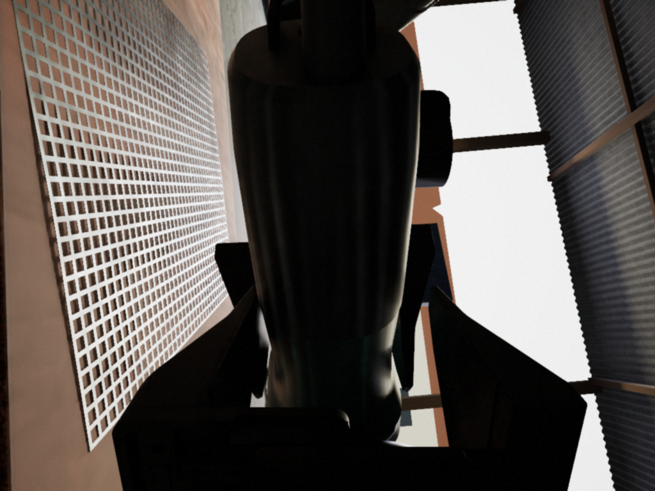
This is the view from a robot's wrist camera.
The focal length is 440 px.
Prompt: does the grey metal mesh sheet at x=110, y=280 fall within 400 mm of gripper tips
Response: yep

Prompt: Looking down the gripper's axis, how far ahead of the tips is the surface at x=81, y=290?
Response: 112 mm

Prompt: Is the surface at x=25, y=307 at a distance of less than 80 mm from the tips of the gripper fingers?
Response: nope

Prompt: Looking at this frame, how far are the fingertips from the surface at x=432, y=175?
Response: 155 mm

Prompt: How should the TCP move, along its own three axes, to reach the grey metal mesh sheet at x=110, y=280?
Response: left by 185 mm, down by 59 mm, forward by 154 mm

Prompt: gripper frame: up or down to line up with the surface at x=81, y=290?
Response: down

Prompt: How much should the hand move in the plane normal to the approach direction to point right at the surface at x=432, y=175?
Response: right by 67 mm, up by 30 mm

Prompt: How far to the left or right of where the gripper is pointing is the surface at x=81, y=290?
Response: left by 184 mm

